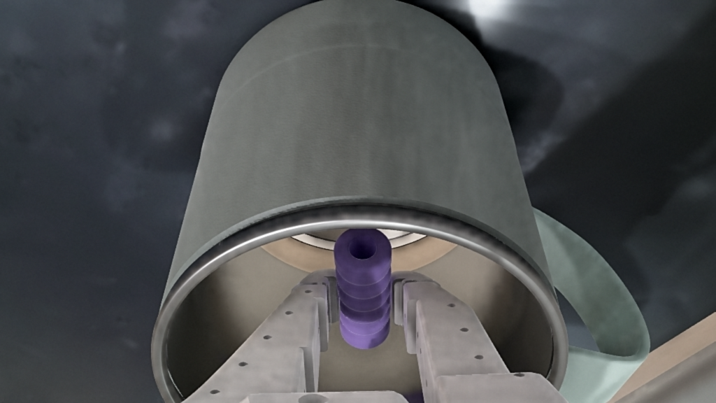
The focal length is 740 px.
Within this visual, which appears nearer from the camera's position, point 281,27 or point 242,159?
point 242,159

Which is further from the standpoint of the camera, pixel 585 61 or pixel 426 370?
pixel 585 61

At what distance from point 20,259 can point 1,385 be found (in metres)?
0.077

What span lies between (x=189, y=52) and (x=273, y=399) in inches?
5.22

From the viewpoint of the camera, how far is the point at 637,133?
231 millimetres

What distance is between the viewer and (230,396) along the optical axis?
0.415 feet

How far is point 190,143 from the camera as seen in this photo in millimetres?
233

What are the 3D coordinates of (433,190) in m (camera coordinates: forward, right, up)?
(0.138, 0.014, 0.002)

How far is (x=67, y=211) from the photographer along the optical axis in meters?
0.251

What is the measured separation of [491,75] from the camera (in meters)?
0.207

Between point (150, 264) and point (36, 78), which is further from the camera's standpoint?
point (150, 264)

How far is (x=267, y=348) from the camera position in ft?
0.467

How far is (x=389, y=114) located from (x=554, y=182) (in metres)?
0.106

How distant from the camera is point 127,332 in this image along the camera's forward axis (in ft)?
0.946

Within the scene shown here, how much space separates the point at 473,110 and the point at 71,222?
0.495 feet

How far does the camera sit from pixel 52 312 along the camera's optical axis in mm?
281

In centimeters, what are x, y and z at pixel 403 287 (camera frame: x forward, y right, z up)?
(16.8, 1.0, -1.9)

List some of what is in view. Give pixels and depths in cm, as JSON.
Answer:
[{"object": "purple pen grip", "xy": [366, 262], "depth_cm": 16.0}]
